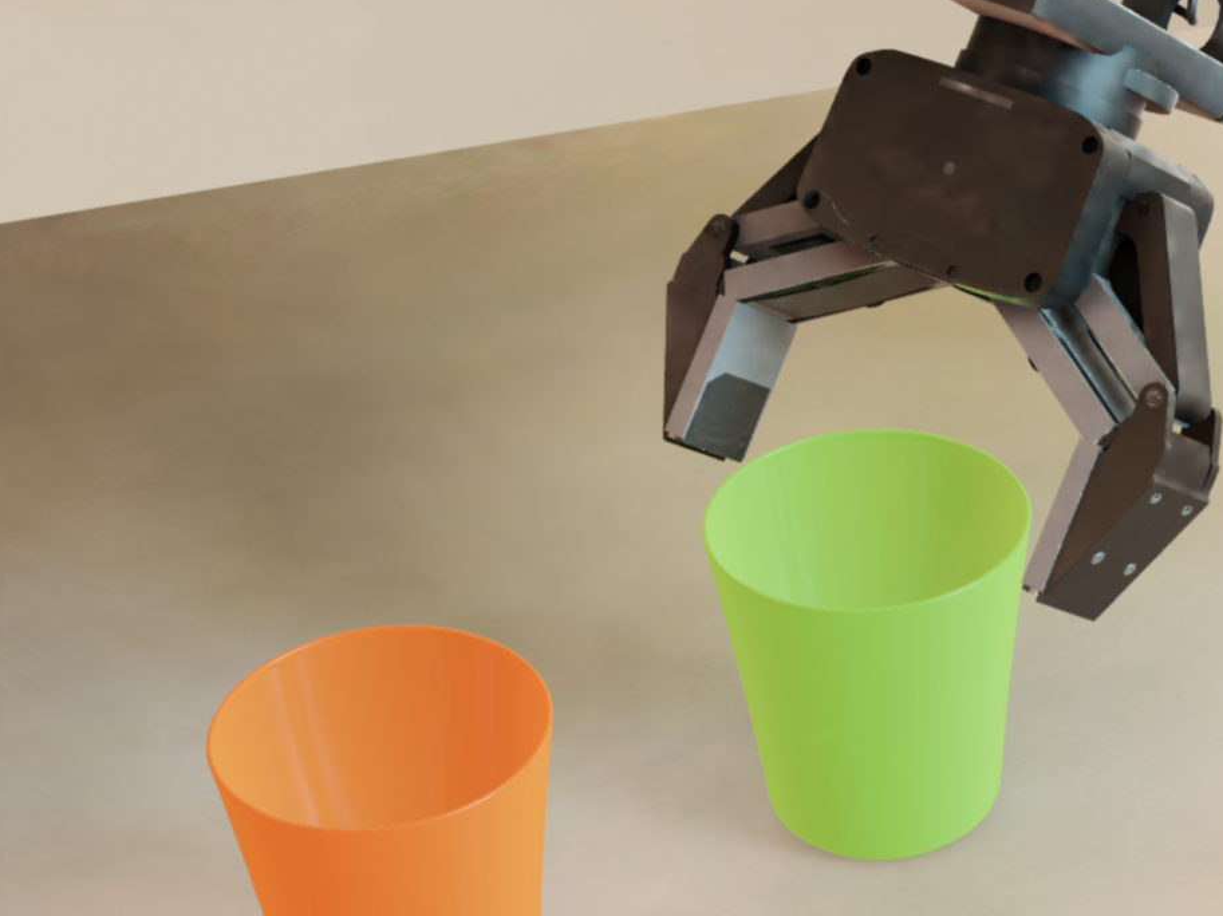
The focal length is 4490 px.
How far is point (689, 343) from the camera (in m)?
1.103
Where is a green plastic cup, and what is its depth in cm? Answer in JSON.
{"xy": [883, 549], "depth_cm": 112.1}
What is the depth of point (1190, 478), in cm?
103.2
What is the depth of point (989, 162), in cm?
104.7
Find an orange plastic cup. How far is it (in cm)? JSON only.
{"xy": [415, 761], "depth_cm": 106.6}
